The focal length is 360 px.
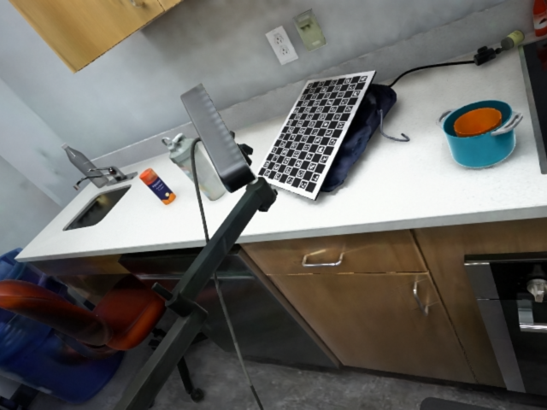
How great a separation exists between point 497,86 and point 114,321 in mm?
1641

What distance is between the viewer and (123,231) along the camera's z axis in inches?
52.72

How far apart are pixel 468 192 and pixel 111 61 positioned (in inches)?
57.31

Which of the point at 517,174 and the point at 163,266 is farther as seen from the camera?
the point at 163,266

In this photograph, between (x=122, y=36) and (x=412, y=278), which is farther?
(x=122, y=36)

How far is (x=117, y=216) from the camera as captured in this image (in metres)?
1.486

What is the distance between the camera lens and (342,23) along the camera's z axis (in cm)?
106.2

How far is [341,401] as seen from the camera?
1364 millimetres

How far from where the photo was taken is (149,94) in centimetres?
155.4

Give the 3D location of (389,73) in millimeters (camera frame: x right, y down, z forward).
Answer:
(362, -409, 1103)

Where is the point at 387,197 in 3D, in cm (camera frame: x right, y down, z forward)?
(23.7, -1.5, 73.4)

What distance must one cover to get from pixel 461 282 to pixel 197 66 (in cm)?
115.1

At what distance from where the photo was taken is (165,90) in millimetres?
1509

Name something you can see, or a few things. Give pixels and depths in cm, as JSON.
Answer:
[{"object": "blue pot", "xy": [498, 149], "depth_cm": 61.9}, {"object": "calibration board", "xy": [320, 116], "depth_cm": 99.8}, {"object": "oven knob", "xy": [537, 289], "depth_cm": 63.2}, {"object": "orange chair", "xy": [126, 325], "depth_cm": 153.0}]

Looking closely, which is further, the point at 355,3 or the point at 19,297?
the point at 19,297

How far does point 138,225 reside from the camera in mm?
1300

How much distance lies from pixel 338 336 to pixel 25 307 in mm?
1102

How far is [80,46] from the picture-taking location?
3.360ft
